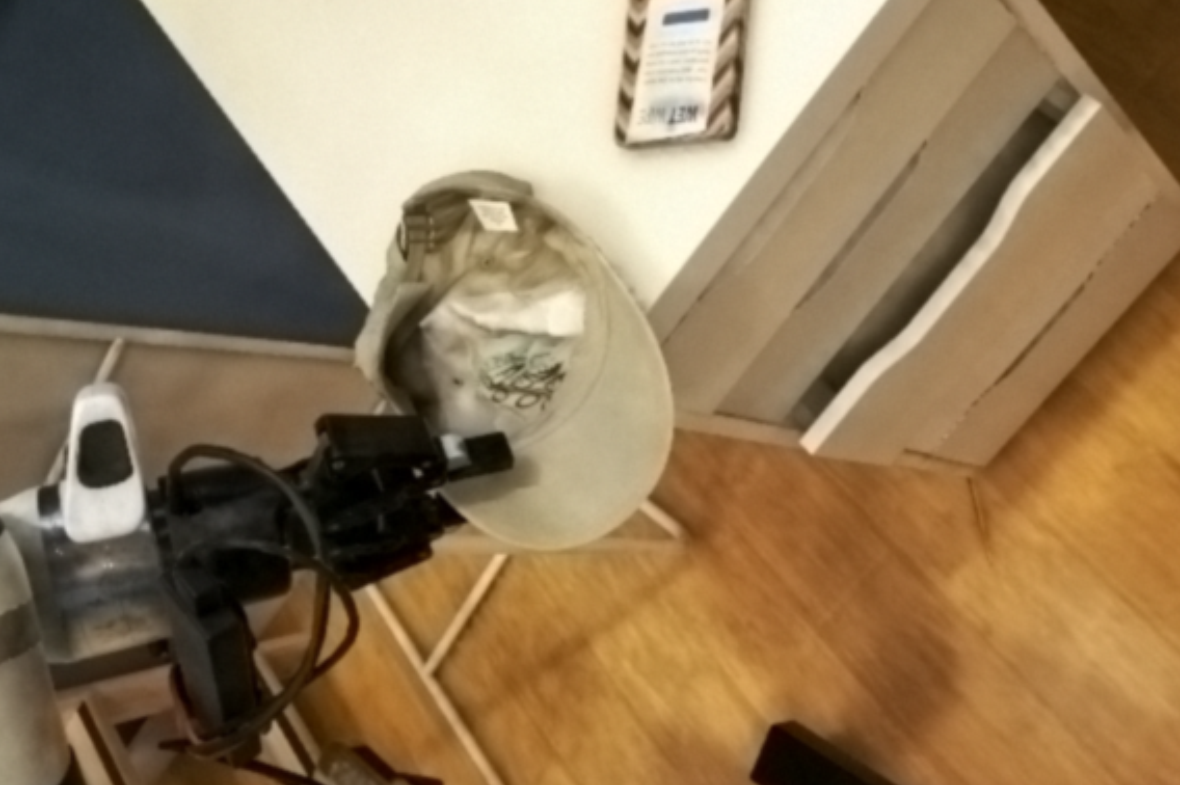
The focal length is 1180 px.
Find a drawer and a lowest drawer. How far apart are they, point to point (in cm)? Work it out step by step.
Drawer: at (967, 150), depth ≈ 81.5 cm
Lowest drawer: at (1023, 379), depth ≈ 119.5 cm
Offset across the image ≈ 20.7 cm
Depth offset = 119.5 - 81.5 = 38.0 cm
Total distance = √(offset across the image² + depth offset²) = √(20.7² + 38.0²) = 43.3 cm
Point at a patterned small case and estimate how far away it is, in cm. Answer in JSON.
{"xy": [730, 50], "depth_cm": 65.6}
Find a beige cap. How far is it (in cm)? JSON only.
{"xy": [588, 405], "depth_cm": 67.9}
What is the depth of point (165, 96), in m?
1.250
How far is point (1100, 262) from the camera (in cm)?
110.9
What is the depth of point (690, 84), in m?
0.666
